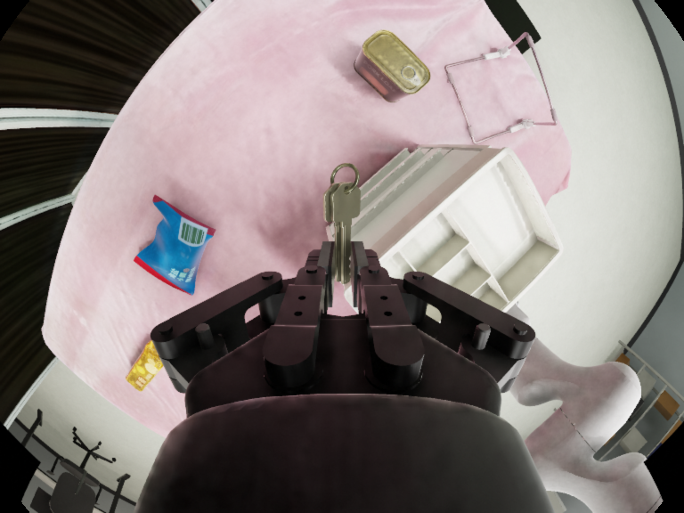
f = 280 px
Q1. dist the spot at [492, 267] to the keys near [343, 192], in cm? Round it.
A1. 22 centimeters.

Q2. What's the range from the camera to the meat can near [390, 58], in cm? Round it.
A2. 29 centimeters.

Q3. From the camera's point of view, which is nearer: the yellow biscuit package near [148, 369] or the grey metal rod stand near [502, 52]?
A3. The grey metal rod stand.

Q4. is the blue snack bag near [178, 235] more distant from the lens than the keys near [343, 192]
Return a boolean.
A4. True

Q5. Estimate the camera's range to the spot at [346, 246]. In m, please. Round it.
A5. 0.15 meters.

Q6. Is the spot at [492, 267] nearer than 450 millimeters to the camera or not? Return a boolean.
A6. True

